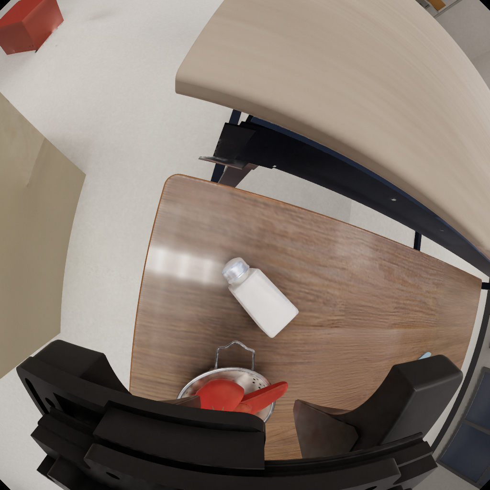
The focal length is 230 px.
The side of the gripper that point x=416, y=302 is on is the right.
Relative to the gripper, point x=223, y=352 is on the left.
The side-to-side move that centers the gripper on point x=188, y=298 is 0.06 m left.
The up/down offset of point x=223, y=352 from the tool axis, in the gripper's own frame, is 0.02 m down.
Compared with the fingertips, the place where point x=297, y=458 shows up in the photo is lower.
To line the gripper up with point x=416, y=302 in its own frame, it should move 0.27 m right and 0.02 m down.
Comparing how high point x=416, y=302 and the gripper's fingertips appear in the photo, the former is higher.
